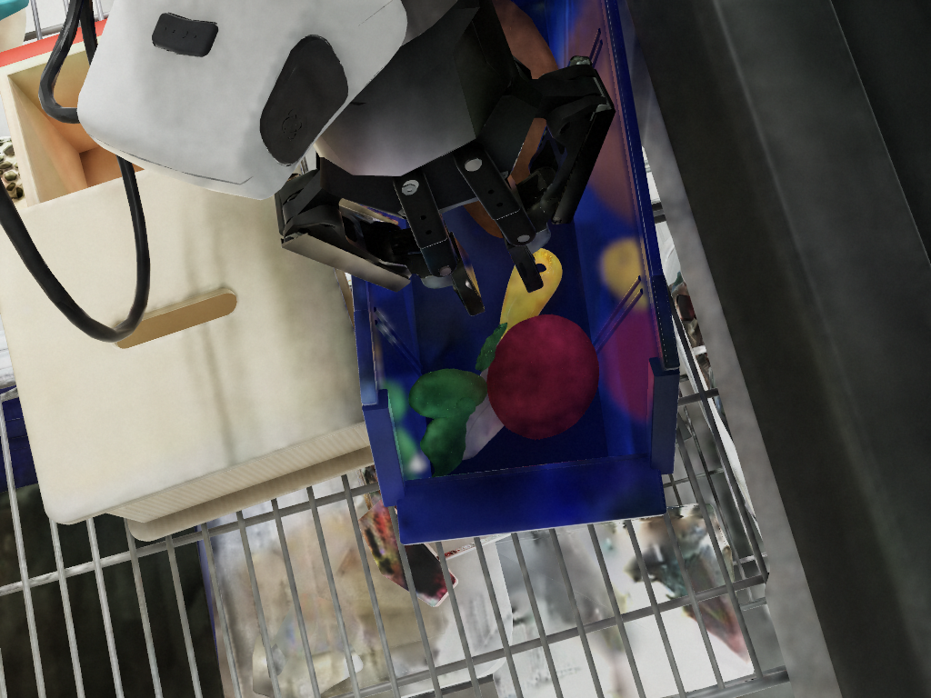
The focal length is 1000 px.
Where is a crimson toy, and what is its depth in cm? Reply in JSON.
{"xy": [541, 393], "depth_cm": 50.8}
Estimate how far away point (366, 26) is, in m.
0.262
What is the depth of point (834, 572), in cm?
25.6
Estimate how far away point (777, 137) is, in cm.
26.3
